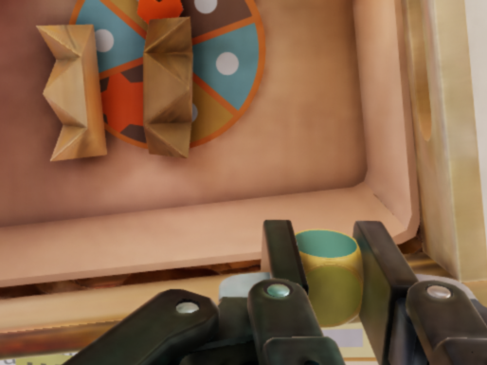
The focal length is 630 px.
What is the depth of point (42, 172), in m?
0.321
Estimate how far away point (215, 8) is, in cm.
30.3
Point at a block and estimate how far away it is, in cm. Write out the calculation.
Pixel: (70, 79)
Endpoints: (64, 24), (78, 158)
Span in pixels = √((78 - 64)² + (158 - 24)²) = 135 px
Real span ≈ 6.3 cm
Depth = focal length × real span / span in pixels = 630 × 6.3 / 135 = 29.4 cm
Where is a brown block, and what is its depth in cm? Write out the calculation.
Pixel: (166, 95)
Endpoints: (168, 18), (168, 156)
Span in pixels = 156 - 18 = 138 px
Real span ≈ 6.3 cm
Depth = focal length × real span / span in pixels = 630 × 6.3 / 138 = 28.8 cm
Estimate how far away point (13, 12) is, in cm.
31.0
